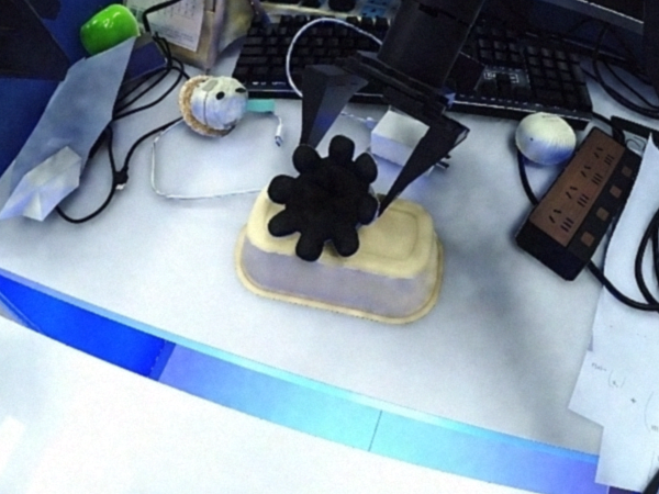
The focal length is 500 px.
camera depth of the plastic wrap at (64, 141):
49.9 centimetres
the spot at pixel (611, 0) depth estimate:
44.7 centimetres
depth at the spot at pixel (113, 31):
56.5 centimetres
the spot at pixel (7, 8) z-depth:
16.2 centimetres
camera range to the spot at pixel (222, 175):
50.4 centimetres
